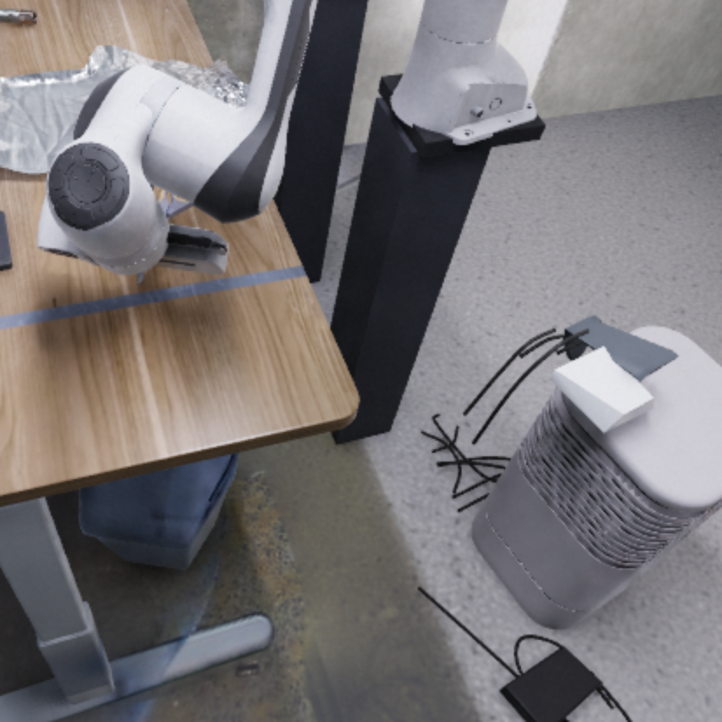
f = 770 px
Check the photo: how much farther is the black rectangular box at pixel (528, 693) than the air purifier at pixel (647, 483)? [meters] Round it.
around 0.3 m

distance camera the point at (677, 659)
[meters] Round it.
around 1.7 m

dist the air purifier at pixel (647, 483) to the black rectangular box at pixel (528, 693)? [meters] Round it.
around 0.6 m

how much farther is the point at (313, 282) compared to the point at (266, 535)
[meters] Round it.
around 0.5 m

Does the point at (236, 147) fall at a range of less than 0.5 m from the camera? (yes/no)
no

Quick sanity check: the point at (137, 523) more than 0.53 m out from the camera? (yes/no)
yes

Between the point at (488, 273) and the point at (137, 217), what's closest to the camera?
the point at (137, 217)

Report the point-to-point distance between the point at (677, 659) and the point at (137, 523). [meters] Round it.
around 1.1 m

